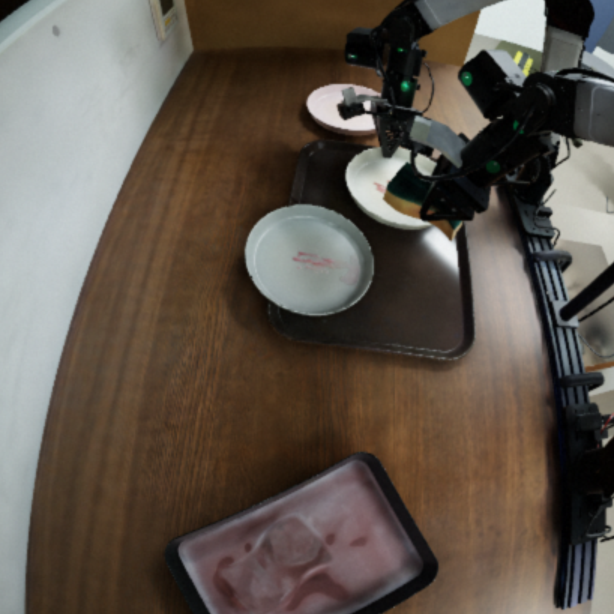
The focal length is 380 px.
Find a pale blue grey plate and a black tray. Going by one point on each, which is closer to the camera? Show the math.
Pale blue grey plate: pixel (291, 257), depth ≈ 54.9 cm
Black tray: pixel (338, 541), depth ≈ 37.8 cm
Comparison: 37.8 < 54.9
Answer: black tray
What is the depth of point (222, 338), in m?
0.51
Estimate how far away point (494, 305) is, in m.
0.53
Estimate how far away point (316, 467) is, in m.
0.43
